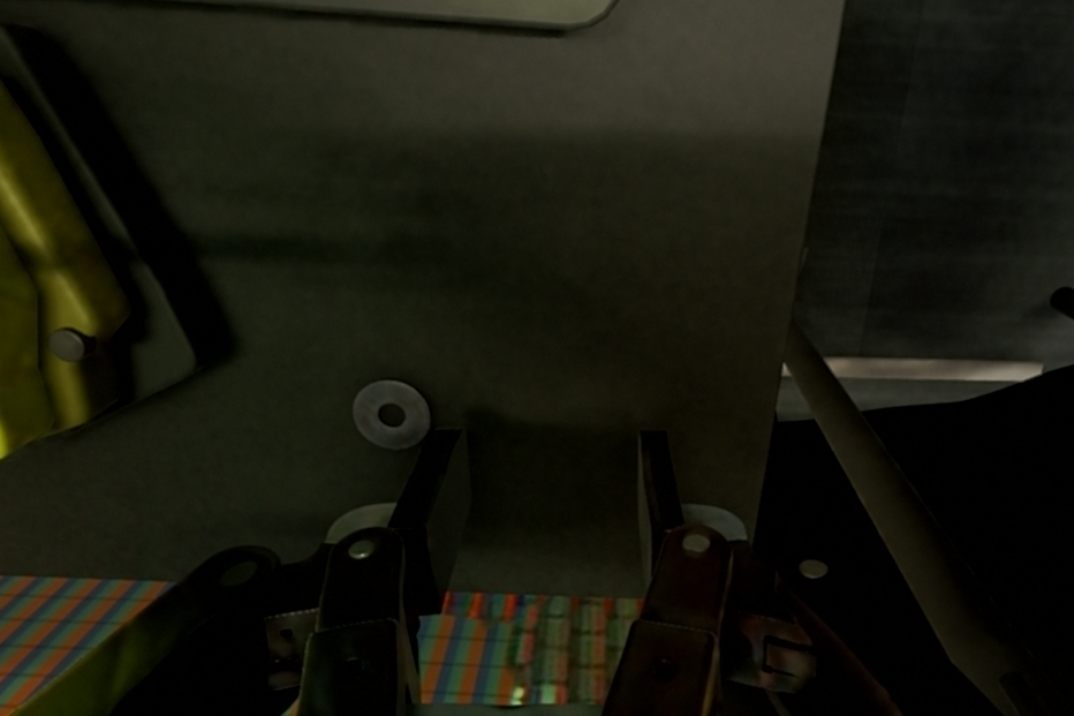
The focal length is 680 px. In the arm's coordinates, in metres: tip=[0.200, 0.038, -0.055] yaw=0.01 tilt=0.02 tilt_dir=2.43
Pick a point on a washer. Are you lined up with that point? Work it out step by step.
Washer: pixel (387, 389)
Where the gripper would land: (556, 434)
Offset right in the picture: about -0.041 m
Offset up in the picture: about 0.014 m
Picture right, in the arm's axes = (cos(yaw), sin(yaw)) = (cos(0.01), sin(0.01)) = (1.000, 0.010)
Picture up, in the arm's axes = (-sin(yaw), cos(yaw)) = (-0.010, 1.000)
Move = offset right * picture right + offset up * picture up = -0.041 * (1.000, 0.010) + 0.014 * (-0.010, 1.000) = (-0.041, 0.014) m
Target = tip + move = (0.200, 0.038) + (-0.041, 0.014) = (0.159, 0.052) m
Length of the move = sqrt((-0.041)^2 + 0.014^2) = 0.043 m
Lined up (within 0.02 m)? 0.043 >= 0.02, so no
